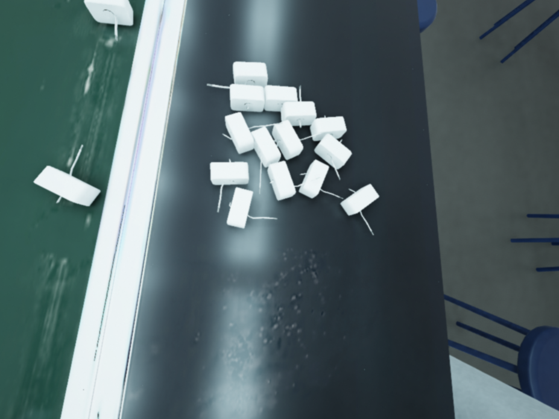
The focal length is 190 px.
the point at (477, 233) vs the white block at (235, 210) closest: white block at (235, 210)
the point at (438, 365) camera distance (m): 0.224
the point at (196, 174) depth value (m): 0.208
the white belt rail at (129, 264) depth estimate (m): 0.175
